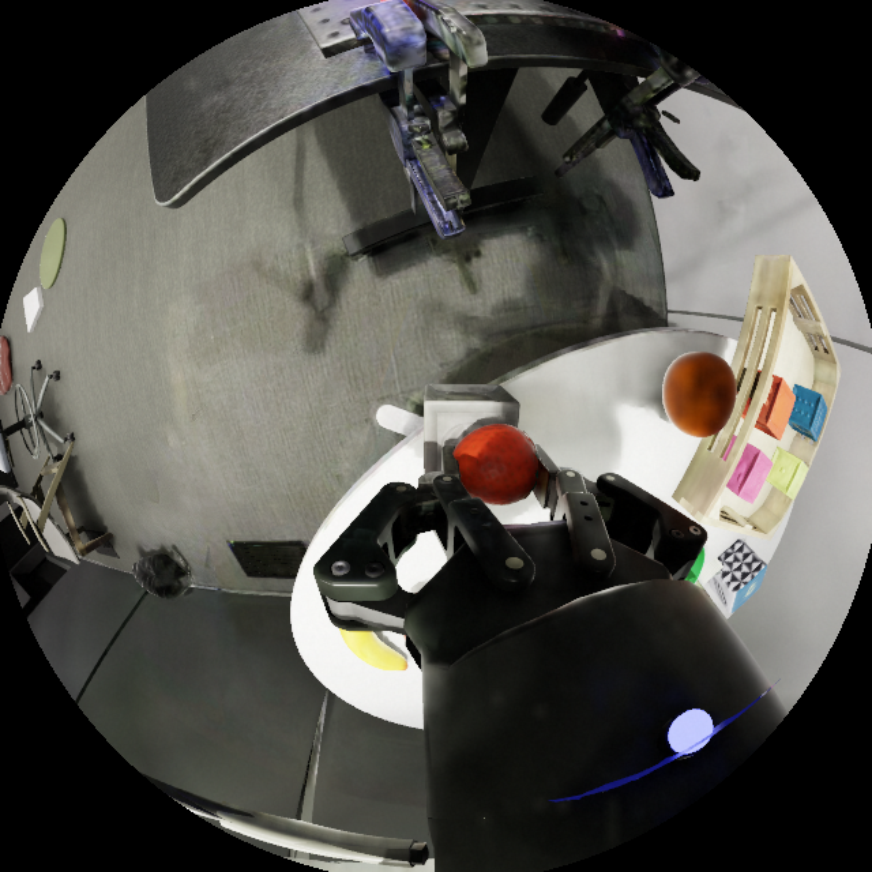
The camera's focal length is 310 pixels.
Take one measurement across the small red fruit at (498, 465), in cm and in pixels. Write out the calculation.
Real size ≈ 4.2 cm
Endpoints: (486, 425), (511, 504)
Apparent size = √((511 - 486)² + (504 - 425)²) = 83 px
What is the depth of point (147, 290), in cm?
76.4
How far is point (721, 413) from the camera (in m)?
0.158
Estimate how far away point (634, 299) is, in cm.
85.9
